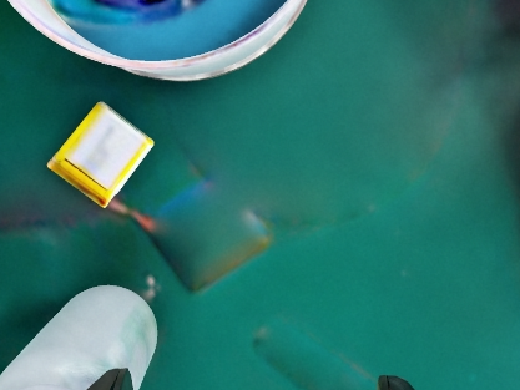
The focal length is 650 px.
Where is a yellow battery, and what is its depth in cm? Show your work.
Position in the image: (97, 158)
Edges: (75, 187), (127, 120)
Span in the image = √((127 − 75)² + (187 − 120)²) = 85 px
Real span ≈ 2.8 cm
Distance = focal length × real span / span in the image = 650 × 2.8 / 85 = 21.4 cm
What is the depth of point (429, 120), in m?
0.216
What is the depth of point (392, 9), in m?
0.211
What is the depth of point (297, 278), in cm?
22.3
